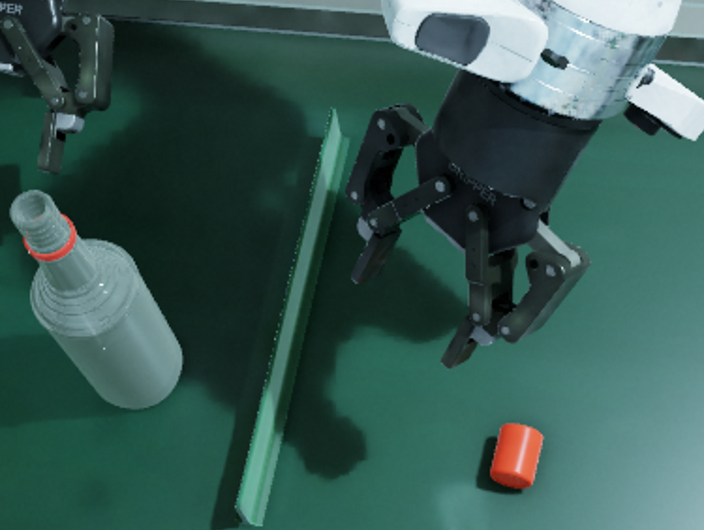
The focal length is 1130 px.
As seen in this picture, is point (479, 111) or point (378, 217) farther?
point (378, 217)

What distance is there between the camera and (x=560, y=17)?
0.49 meters

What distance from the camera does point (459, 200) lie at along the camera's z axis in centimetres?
59.4

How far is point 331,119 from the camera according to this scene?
0.86 metres

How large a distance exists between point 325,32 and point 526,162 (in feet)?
1.48

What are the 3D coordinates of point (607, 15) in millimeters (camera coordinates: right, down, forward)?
(110, -107, 488)

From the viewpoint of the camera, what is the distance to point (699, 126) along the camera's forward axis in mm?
599

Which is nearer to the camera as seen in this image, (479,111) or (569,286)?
(479,111)

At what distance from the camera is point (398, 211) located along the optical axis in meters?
0.62

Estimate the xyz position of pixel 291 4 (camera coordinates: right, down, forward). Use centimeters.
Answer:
(-4.9, -21.3, 93.5)

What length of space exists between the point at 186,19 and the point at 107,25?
0.24 metres

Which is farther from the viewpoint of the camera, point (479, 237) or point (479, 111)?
point (479, 237)

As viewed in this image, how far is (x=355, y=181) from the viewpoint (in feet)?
2.08

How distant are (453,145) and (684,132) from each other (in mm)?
127

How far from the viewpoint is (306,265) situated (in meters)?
0.84

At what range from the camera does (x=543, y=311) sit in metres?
0.58

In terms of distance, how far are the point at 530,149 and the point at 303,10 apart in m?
0.44
